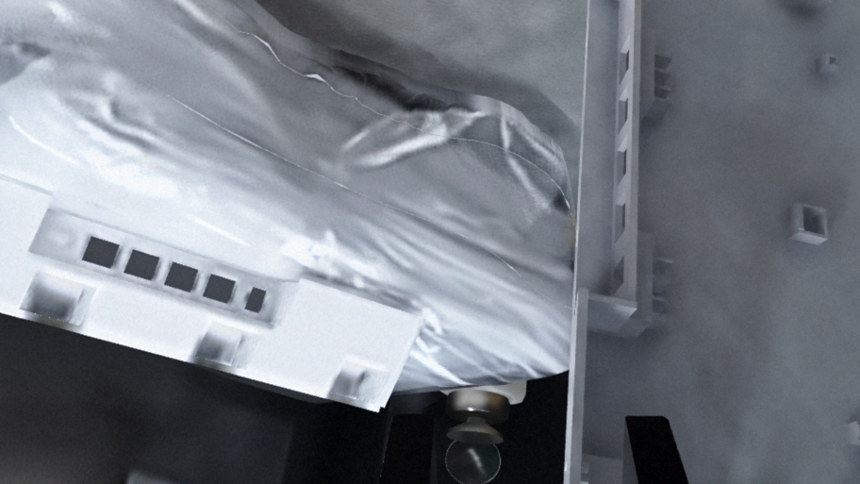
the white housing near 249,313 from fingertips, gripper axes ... Left by 103 mm, down by 100 mm and forward by 208 mm
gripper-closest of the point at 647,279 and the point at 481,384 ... The point at 647,279
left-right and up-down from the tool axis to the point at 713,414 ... Right by 53 mm and down by 54 mm
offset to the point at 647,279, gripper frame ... Right by 35 mm, down by 17 mm and forward by 91 mm
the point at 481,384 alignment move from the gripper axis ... Left by 11 mm and down by 230 mm
